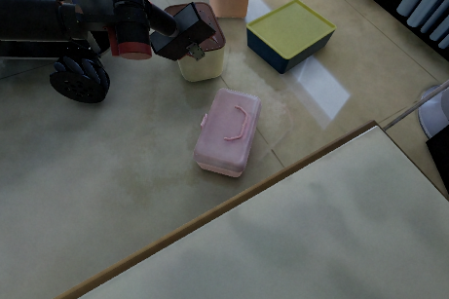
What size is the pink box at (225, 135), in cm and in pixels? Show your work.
Physical size ≈ 25.6 cm
Endpoints: (215, 172), (238, 91)
Apparent size = √((238 − 215)² + (172 − 91)²) = 84 px
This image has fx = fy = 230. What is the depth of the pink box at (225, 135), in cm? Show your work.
Distance = focal length × physical size / apparent size = 230 × 25.6 / 84 = 70.1 cm
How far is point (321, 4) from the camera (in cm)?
112.7
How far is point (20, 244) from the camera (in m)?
0.591
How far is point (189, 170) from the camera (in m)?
0.710
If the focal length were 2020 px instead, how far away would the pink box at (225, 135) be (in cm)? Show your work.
Distance = focal length × physical size / apparent size = 2020 × 25.6 / 84 = 615.6 cm
